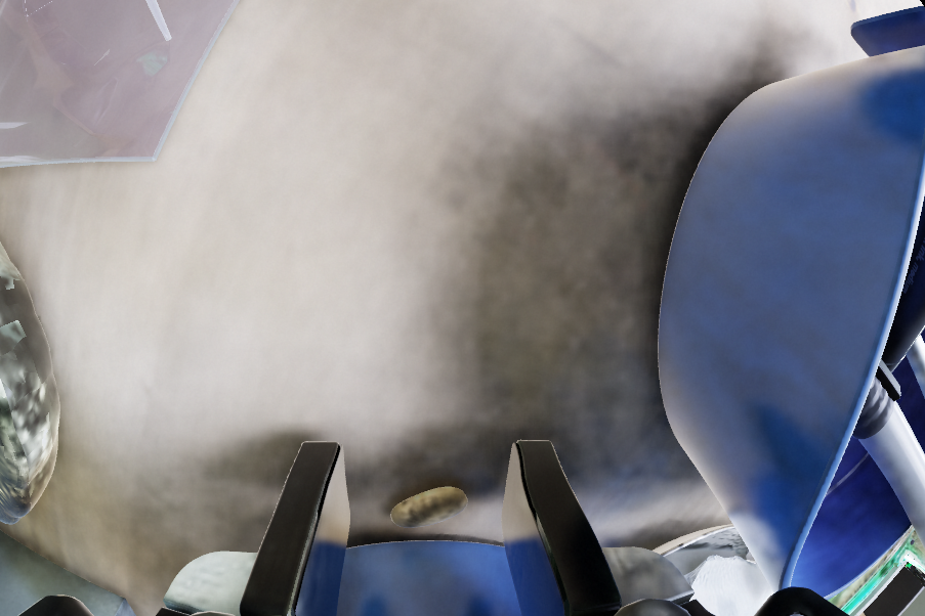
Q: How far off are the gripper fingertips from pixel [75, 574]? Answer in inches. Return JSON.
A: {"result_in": 7}
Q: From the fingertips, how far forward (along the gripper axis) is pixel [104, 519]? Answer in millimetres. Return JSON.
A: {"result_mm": 7}
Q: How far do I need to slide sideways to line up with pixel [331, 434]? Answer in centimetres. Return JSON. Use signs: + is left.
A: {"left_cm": 2}
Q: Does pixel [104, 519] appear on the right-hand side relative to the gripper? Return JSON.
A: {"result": false}
